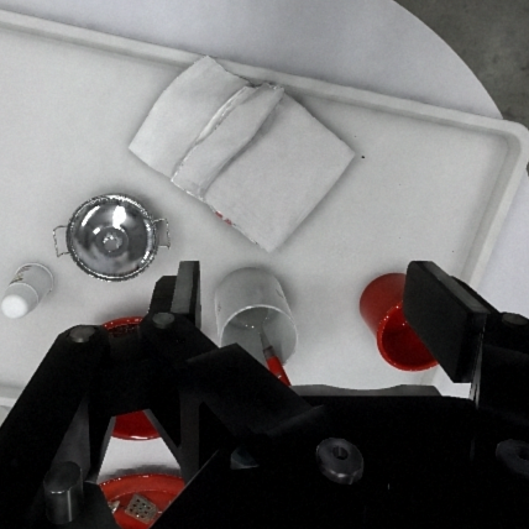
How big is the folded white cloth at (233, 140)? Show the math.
Physical span ≈ 20.4 cm
Edges: (164, 89), (318, 202)
Apparent span = sqrt((318 - 164)^2 + (202 - 89)^2) = 191 px
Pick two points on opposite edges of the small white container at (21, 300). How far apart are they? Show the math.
Physical span ≈ 4.1 cm
Edges: (12, 278), (39, 303)
Apparent span = sqrt((39 - 12)^2 + (303 - 278)^2) = 37 px
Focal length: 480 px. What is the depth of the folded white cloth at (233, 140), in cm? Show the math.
Depth = focal length * physical span / apparent span = 480 * 20.4 / 191 = 51.3 cm
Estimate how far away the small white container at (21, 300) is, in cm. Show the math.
Depth = focal length * physical span / apparent span = 480 * 4.1 / 37 = 53.2 cm
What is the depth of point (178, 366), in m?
0.099
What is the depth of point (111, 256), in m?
0.512
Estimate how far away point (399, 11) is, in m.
0.504
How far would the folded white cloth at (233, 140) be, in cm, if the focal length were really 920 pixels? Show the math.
Depth = focal length * physical span / apparent span = 920 * 20.4 / 191 = 98.3 cm
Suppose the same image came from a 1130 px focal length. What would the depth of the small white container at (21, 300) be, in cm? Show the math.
Depth = focal length * physical span / apparent span = 1130 * 4.1 / 37 = 125.2 cm
